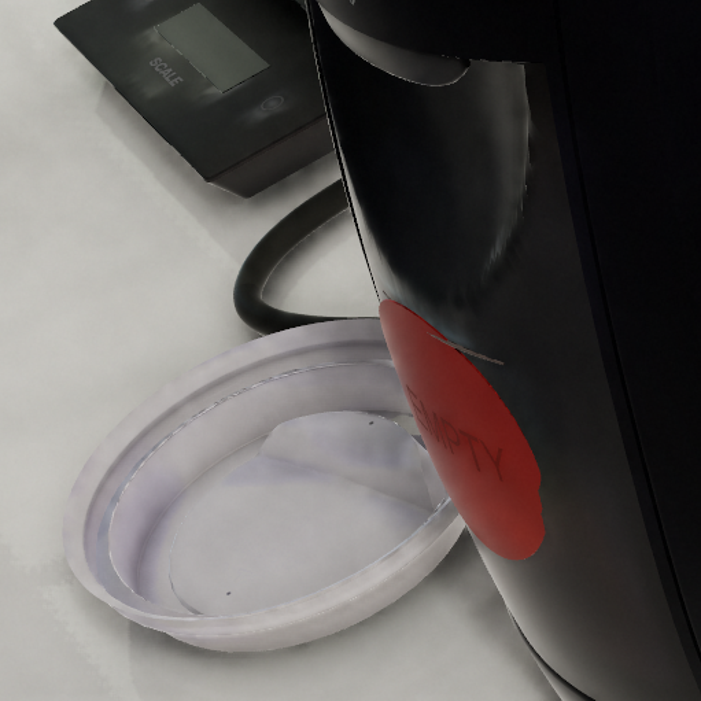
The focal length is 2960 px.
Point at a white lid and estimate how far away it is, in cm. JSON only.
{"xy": [244, 523], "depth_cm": 62.3}
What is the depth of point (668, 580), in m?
0.477
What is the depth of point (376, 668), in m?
0.574
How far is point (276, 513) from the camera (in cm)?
62.1
